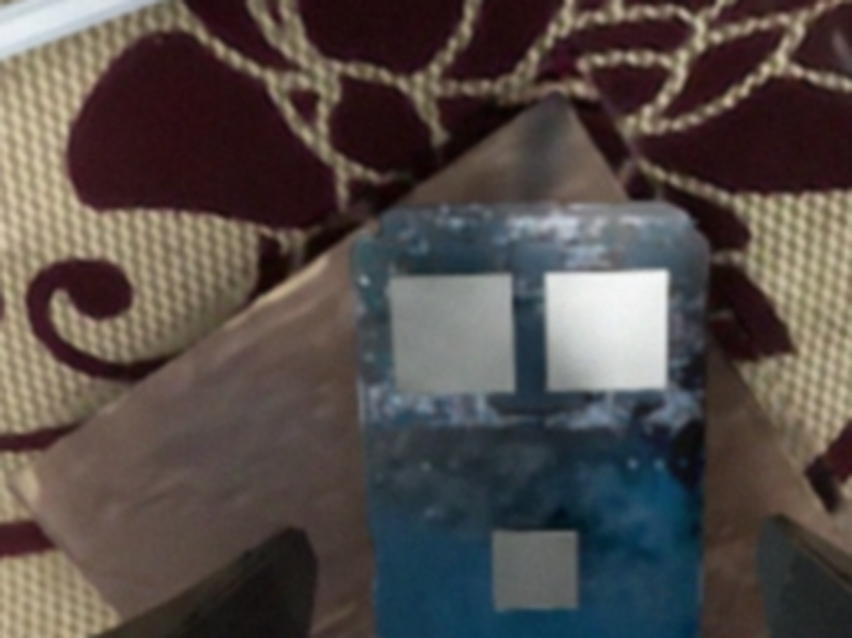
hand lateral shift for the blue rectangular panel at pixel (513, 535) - left: 0.1 inches
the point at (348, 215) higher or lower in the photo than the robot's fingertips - higher
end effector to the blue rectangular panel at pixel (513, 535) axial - 0.3 inches
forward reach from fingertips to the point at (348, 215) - 2.1 inches
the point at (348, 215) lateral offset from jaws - left: 1.3 inches
